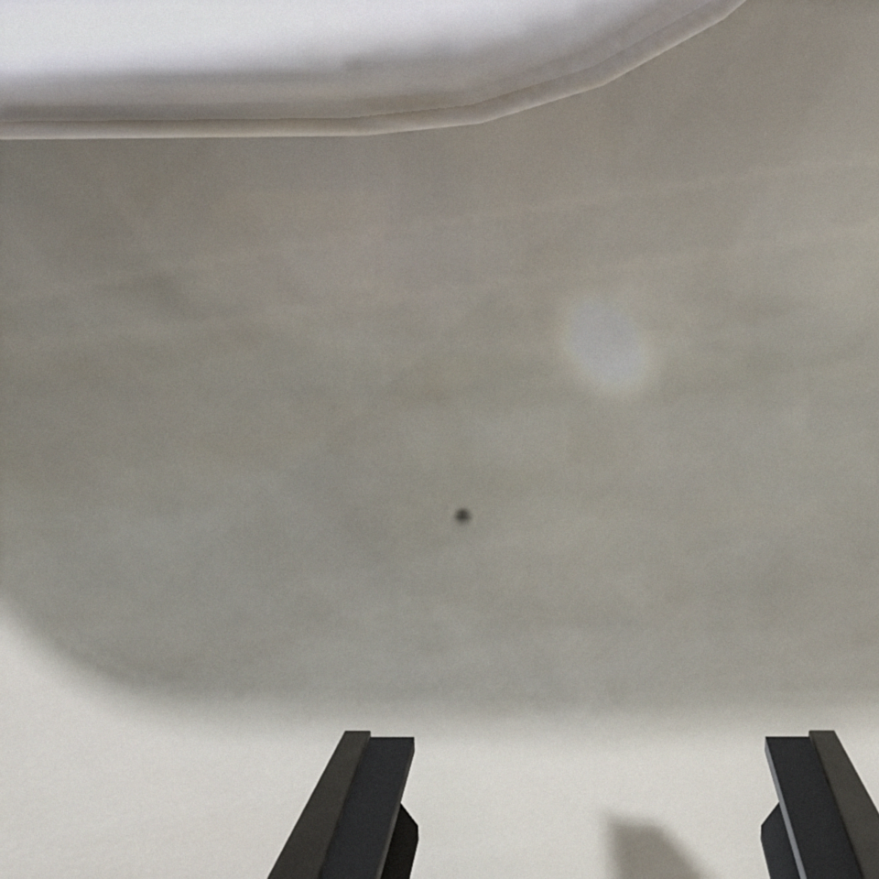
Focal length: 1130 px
(1) Determine, in the wrist camera frame, whether the TCP must shift up or down to point straight at point 602,113.
Solution: up
(2) How far across, left or right, is point 602,113 from the jaws?
Solution: right 0.2 cm
(3) In a straight line, how far is point 590,505 from the fingertips?
Solution: roughly 5.9 cm
